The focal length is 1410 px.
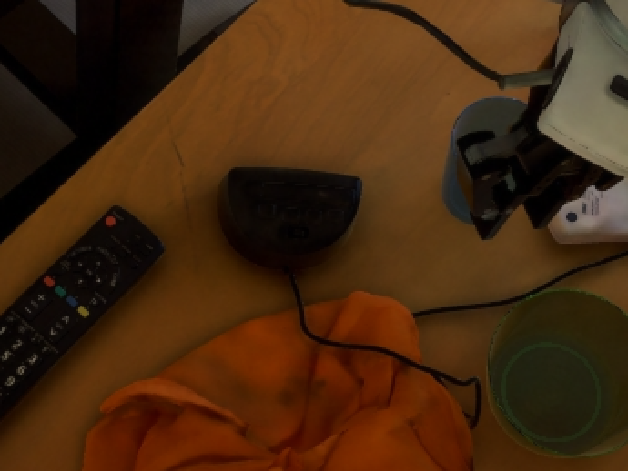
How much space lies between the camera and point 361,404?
36.56 inches

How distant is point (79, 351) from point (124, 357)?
31 mm

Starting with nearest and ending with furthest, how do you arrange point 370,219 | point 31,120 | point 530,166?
1. point 530,166
2. point 370,219
3. point 31,120

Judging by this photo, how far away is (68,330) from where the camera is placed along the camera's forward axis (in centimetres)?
95.6

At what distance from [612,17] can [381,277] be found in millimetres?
384

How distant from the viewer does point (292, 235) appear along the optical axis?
99.1 cm

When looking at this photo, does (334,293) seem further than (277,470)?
Yes

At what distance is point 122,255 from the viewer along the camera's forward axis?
982 millimetres

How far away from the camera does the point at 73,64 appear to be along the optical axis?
1764 millimetres

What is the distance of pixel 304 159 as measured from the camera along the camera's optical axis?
41.48 inches

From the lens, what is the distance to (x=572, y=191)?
0.845 metres

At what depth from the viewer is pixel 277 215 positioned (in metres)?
0.991

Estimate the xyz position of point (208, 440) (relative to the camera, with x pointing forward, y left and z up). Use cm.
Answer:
(89.9, 6.7, -13.1)

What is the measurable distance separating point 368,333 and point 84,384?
197 mm

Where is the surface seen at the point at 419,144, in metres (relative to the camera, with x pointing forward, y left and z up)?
(1.071, -0.080, 0.069)

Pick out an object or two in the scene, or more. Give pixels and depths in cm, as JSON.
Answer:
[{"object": "black remote control", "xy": [70, 293], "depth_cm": 96.7}, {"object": "black power cord", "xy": [299, 302], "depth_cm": 99.5}, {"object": "green bowl", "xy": [583, 355], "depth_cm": 101.8}]

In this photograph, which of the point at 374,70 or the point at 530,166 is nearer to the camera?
the point at 530,166

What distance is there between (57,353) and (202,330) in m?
0.104
